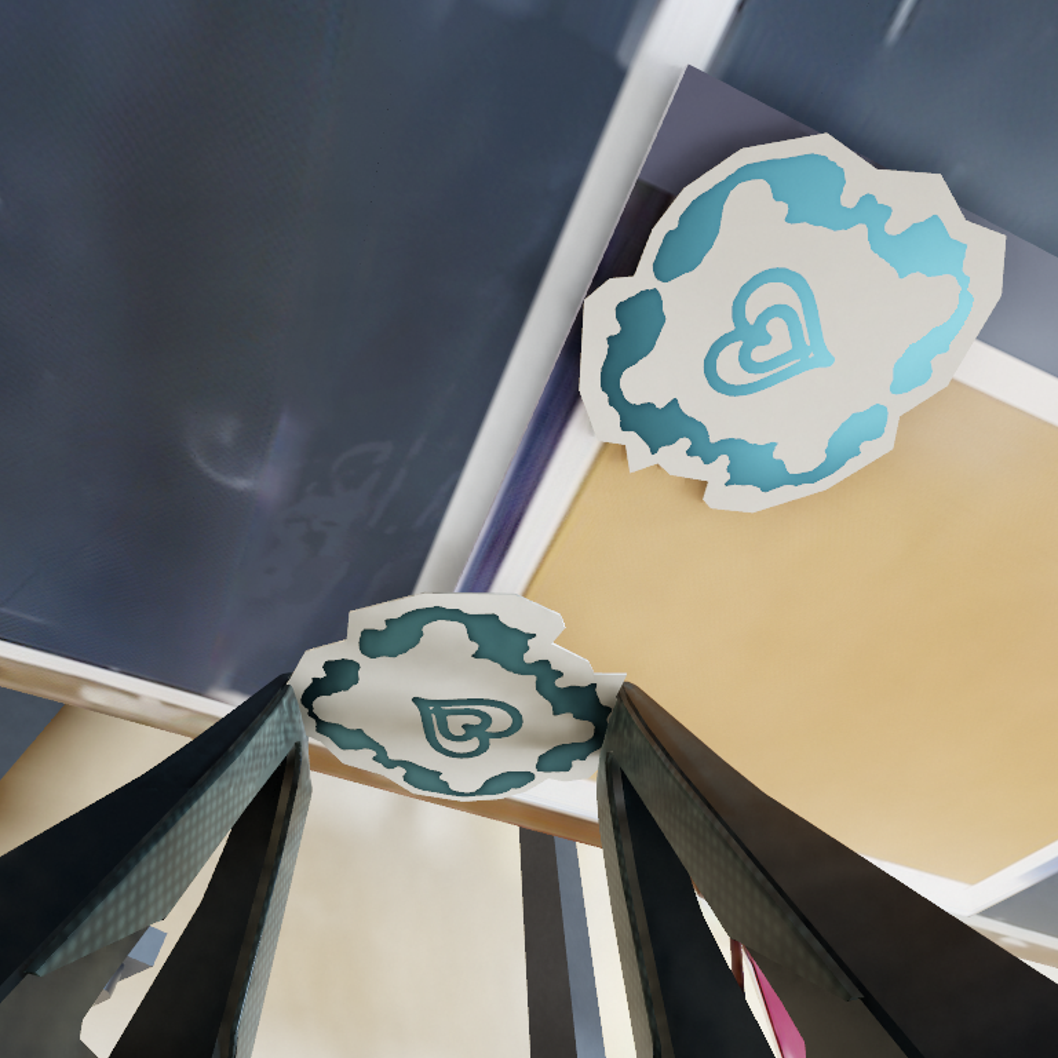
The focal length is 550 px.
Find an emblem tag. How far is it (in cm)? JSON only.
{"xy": [458, 674], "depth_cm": 8.9}
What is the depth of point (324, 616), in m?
0.131
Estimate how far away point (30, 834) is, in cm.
86.0
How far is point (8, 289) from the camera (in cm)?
9.3
